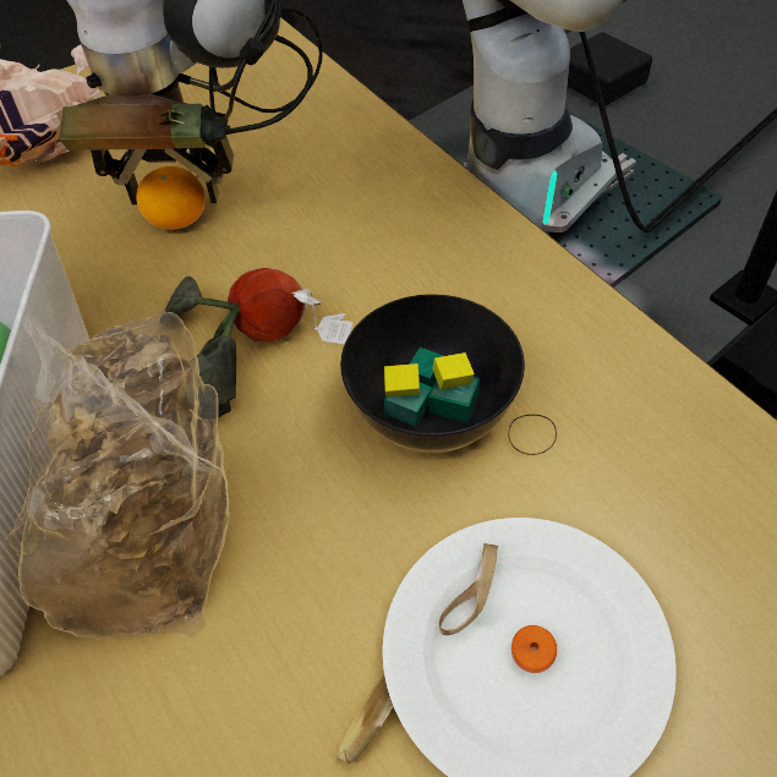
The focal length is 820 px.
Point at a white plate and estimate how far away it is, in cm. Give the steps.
Location: (491, 701)
Opposite edges: (422, 555), (636, 769)
Apparent size = sqrt((636 - 422)**2 + (769 - 555)**2) = 303 px
Physical size ~ 22.5 cm
Distance from the camera = focal length * physical size / apparent size = 820 * 22.5 / 303 = 60.9 cm
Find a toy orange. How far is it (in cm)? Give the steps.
Location: (162, 187)
Opposite edges: (137, 197), (205, 197)
Apparent size = 205 - 137 = 68 px
Physical size ~ 7.5 cm
Distance from the camera = focal length * physical size / apparent size = 820 * 7.5 / 68 = 90.4 cm
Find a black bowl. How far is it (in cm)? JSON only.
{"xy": [485, 353], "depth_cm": 82.3}
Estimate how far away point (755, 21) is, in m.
1.497
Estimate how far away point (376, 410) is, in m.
0.794
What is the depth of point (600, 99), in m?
0.974
